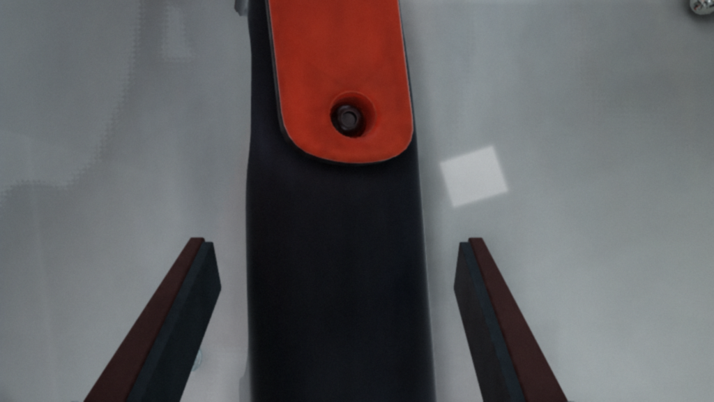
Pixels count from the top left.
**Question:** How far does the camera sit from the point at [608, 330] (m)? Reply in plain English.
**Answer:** The camera is separated from the point at [608, 330] by 0.176m.

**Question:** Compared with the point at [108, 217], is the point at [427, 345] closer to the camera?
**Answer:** yes

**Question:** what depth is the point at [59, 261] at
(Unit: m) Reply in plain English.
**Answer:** The point at [59, 261] lies at roughly 0.247m from the camera.

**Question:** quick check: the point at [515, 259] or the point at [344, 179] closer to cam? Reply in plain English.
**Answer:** Between the point at [344, 179] and the point at [515, 259], the nearer to the camera turns out to be the point at [344, 179].

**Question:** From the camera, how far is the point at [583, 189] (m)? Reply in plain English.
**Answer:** The point at [583, 189] lies at roughly 0.186m from the camera.

